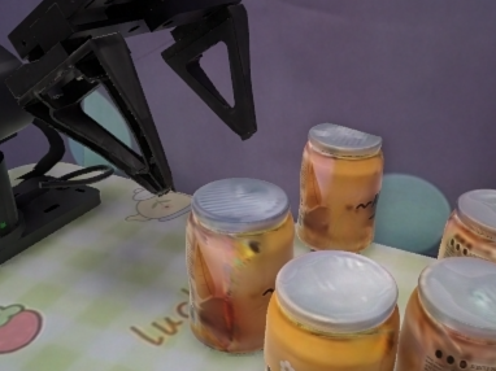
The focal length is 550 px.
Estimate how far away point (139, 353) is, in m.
0.328
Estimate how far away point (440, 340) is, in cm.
24.4
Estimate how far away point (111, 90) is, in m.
0.247
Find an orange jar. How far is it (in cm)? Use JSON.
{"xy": [355, 183], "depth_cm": 40.8}
